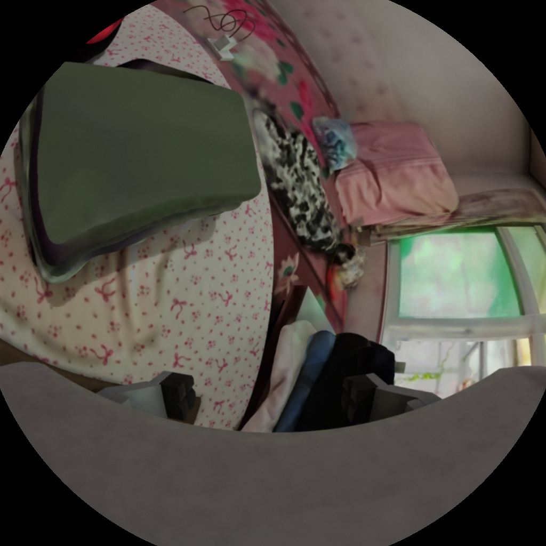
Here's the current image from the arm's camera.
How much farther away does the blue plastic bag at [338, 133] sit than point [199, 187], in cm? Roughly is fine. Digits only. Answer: 67
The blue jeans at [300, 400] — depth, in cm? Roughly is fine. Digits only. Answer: 33
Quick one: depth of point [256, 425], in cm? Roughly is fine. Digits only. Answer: 30
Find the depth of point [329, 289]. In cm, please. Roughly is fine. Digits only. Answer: 86
